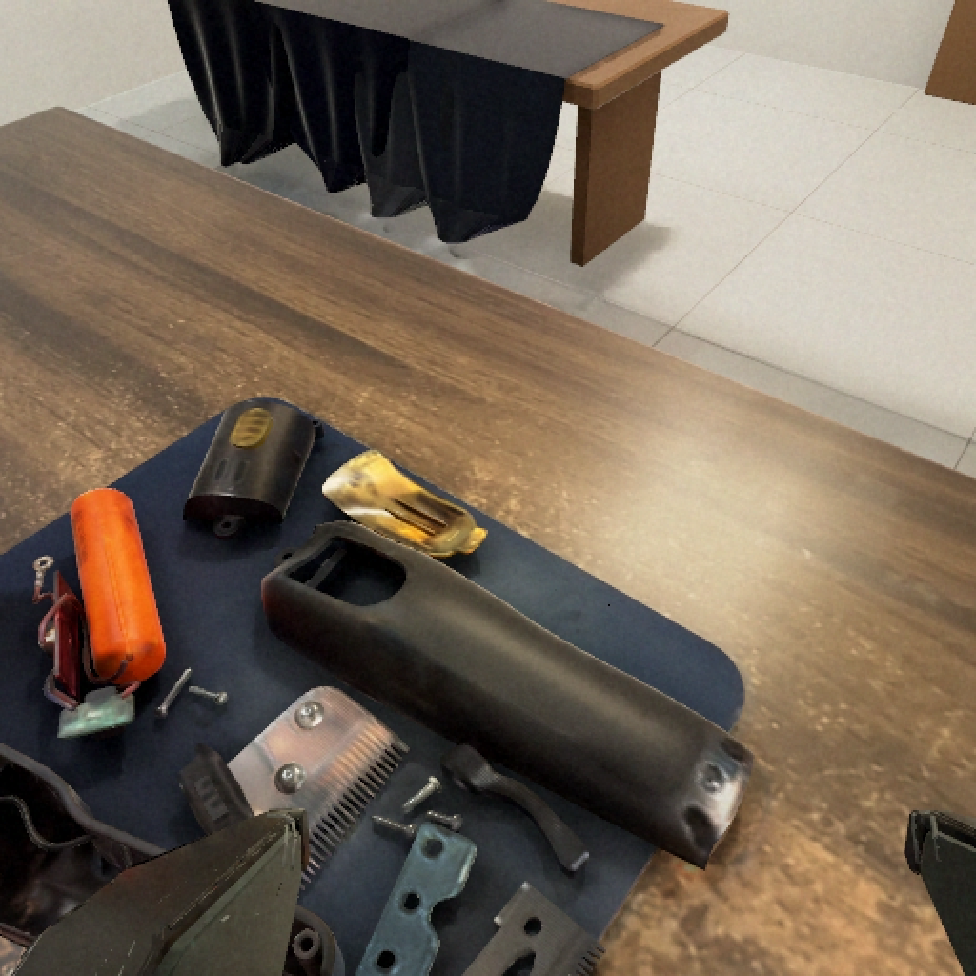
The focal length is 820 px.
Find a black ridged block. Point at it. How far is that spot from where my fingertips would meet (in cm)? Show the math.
Where the fingertips would meet: at (607, 832), depth ≈ 7.7 cm
Black ridged block: at (214, 788), depth ≈ 20.3 cm
Forward = object depth − fingertip depth = 20.3 − 7.7 = 12.6 cm
Right of the fingertips ≈ -7.9 cm
Down from the fingertips ≈ 4.2 cm
Total distance = √(forward² + right² + down²) = √(12.6² + (-7.9)² + 4.2²) = 15.5 cm
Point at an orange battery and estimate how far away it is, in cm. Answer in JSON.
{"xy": [122, 628], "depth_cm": 22.6}
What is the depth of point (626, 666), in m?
0.24
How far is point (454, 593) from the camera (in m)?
0.23
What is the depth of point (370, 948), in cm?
18.0
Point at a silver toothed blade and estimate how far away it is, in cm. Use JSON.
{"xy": [326, 748], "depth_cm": 21.8}
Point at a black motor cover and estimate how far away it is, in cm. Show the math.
Position in the image: (267, 437)
Edge pixels: (207, 452), (294, 489)
Apparent span = √((294 − 207)² + (489 − 452)²) = 95 px
Actual span ≈ 3.3 cm
Depth = focal length × actual span ÷ apparent span = 820 × 3.3 ÷ 95 = 28.5 cm
